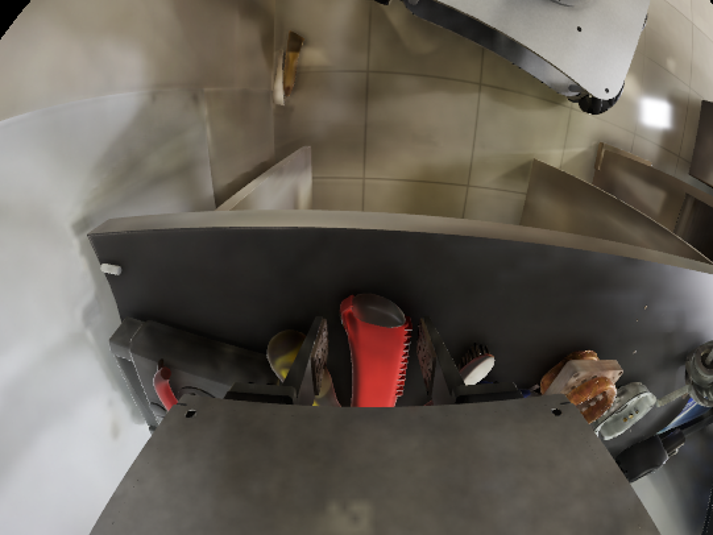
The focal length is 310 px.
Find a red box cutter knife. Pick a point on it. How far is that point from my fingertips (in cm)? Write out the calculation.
Where the fingertips would meet: at (372, 335), depth: about 19.2 cm
Red box cutter knife: at (389, 334), depth: about 18.7 cm
Ahead = object depth - fingertip depth = 18.7 - 19.2 = -0.5 cm
Right of the fingertips: about 1.0 cm
Down from the fingertips: about -0.2 cm
Straight-line distance = sqrt(ahead^2 + right^2 + down^2) = sqrt((-0.5)^2 + 1.0^2 + (-0.2)^2) = 1.1 cm
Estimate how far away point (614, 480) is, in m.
0.06
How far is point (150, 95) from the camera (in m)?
0.24
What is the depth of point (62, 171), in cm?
15.1
